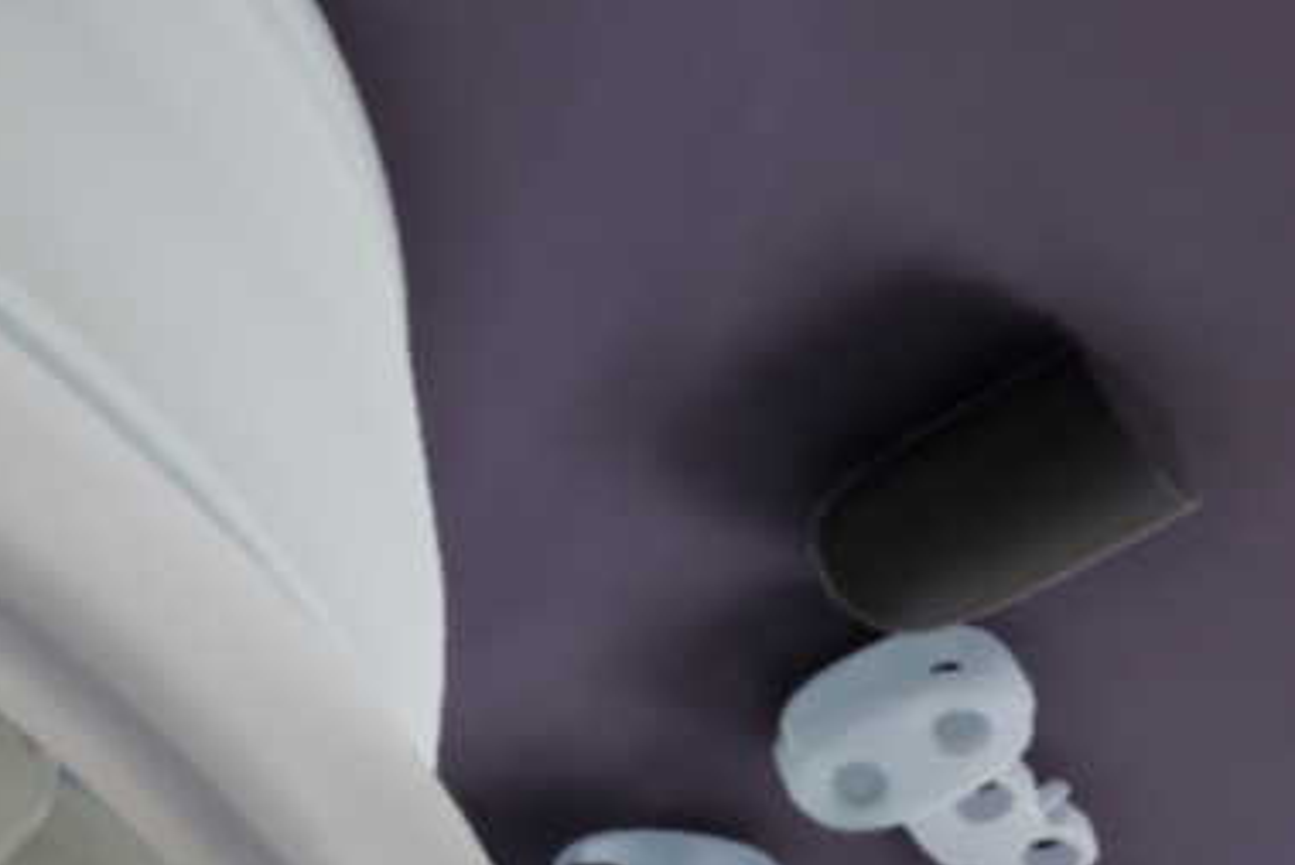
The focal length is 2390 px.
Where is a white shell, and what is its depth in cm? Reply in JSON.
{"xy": [876, 750], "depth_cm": 20.0}
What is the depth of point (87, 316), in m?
0.108
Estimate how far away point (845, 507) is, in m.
0.186
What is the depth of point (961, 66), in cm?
17.1
